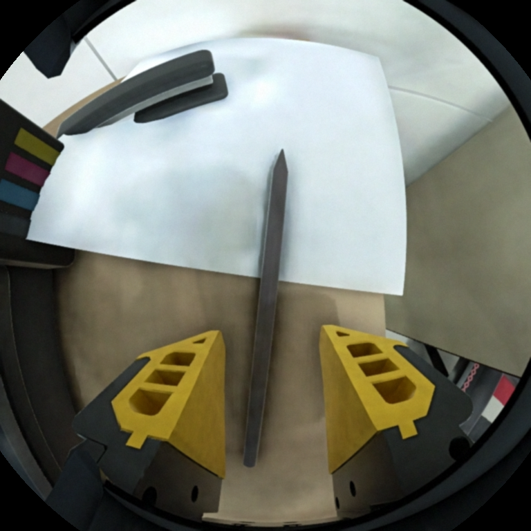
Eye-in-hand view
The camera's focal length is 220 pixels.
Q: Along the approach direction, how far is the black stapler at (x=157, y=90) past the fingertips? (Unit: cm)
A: ~7 centimetres.
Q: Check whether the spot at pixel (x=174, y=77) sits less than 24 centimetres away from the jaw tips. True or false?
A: True.
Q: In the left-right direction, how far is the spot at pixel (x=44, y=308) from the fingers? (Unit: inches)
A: Left 6 inches.
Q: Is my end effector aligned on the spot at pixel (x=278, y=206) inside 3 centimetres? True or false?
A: False.
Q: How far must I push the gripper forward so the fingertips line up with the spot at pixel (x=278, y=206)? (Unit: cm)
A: ~3 centimetres.
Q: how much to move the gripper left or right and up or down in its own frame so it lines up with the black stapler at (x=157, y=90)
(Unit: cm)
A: Left 7 centimetres; up 12 centimetres.
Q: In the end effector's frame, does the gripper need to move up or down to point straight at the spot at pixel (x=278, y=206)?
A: Up.
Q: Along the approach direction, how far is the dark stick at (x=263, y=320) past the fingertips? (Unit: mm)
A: ~7 millimetres.
